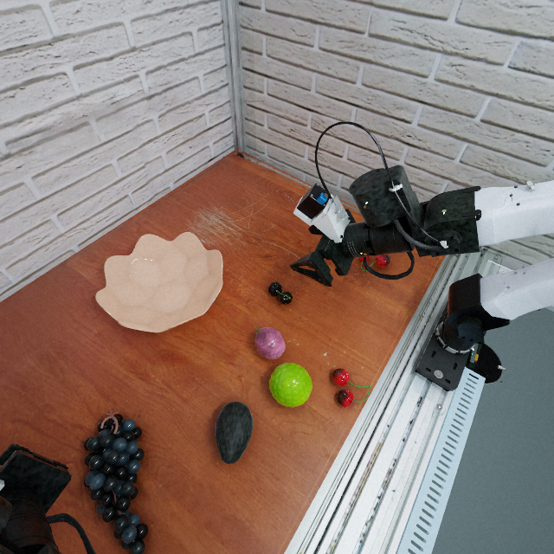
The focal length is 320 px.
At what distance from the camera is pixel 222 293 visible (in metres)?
0.697

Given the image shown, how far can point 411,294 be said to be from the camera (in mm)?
711

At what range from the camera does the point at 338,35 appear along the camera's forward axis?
0.677m

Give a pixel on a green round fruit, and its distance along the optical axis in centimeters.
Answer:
[294, 392], 50.6 centimeters

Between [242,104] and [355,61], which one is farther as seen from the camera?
[242,104]

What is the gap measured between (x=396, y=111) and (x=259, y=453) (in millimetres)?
736

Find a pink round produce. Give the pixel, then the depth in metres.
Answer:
(268, 338), 0.570 metres

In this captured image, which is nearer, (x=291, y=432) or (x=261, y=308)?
(x=291, y=432)

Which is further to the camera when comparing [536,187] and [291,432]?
[291,432]

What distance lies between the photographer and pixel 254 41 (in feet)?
2.633

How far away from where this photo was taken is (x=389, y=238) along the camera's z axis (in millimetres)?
460

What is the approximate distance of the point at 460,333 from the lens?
52.3 cm

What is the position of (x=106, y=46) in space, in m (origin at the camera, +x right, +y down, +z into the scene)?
(-0.324, -0.437, 0.604)

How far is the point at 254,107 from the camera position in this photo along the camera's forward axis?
93.6 cm

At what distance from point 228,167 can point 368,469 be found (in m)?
0.858

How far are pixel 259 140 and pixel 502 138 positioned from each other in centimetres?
64.6

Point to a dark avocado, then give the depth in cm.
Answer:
(229, 447), 46.1 cm

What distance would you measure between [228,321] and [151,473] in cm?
28.2

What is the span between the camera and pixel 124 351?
60.7cm

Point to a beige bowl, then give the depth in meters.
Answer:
(153,273), 0.700 meters

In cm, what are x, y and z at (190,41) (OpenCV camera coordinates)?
(-20.3, -54.8, 74.4)
